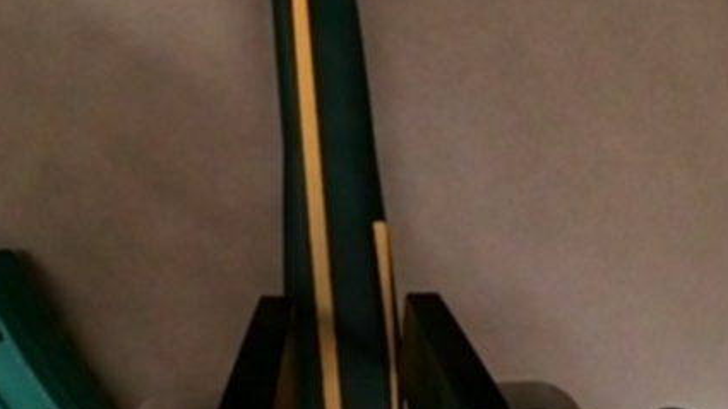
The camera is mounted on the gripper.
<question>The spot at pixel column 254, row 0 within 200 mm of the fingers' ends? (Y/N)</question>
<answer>Y</answer>
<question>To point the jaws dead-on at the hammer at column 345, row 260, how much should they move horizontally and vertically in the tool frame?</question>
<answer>left: 1 mm, up: 15 mm</answer>
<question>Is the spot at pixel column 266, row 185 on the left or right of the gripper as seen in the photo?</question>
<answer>left</answer>
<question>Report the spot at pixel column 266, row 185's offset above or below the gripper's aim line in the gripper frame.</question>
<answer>up: 24 mm</answer>
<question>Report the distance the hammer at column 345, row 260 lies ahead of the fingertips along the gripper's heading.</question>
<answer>about 10 mm</answer>
